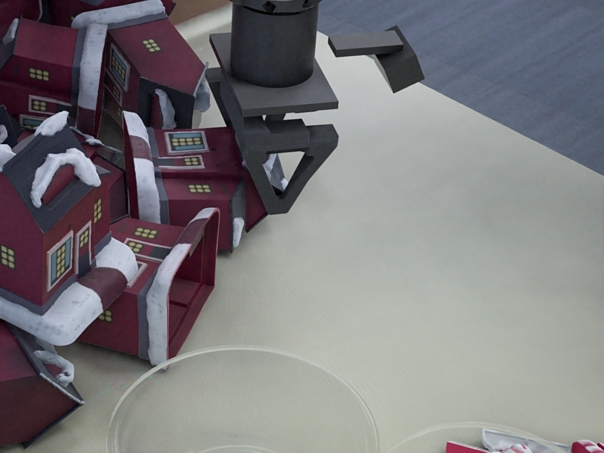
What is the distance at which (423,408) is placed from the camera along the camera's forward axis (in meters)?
0.838

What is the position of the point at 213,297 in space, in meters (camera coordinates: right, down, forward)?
(-0.060, 0.047, 0.910)

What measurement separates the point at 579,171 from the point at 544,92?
5.075ft

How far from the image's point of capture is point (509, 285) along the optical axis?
0.940m

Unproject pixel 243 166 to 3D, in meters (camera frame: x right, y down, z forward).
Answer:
(-0.040, -0.041, 0.935)

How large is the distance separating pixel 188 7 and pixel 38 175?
1.525ft

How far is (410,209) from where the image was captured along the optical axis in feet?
3.298

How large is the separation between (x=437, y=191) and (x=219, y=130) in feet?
0.576

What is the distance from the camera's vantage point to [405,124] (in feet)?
3.606

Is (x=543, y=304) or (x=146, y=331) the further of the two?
(x=543, y=304)

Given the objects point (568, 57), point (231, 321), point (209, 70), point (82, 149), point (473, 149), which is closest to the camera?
point (82, 149)

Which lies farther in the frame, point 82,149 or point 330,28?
point 330,28

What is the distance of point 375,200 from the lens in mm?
1012

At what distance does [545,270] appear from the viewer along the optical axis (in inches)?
37.65

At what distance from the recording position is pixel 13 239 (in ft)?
2.482

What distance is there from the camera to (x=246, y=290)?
0.918 m

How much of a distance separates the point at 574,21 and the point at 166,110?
6.478 ft

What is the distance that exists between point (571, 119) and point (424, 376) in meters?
1.717

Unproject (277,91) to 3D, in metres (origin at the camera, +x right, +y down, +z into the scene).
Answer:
(-0.016, -0.089, 0.897)

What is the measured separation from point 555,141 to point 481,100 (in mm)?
175

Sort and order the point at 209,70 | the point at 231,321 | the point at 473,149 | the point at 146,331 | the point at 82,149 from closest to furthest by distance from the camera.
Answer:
1. the point at 82,149
2. the point at 146,331
3. the point at 231,321
4. the point at 209,70
5. the point at 473,149

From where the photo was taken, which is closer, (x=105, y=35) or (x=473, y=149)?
(x=105, y=35)

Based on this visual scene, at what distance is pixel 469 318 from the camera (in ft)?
2.982
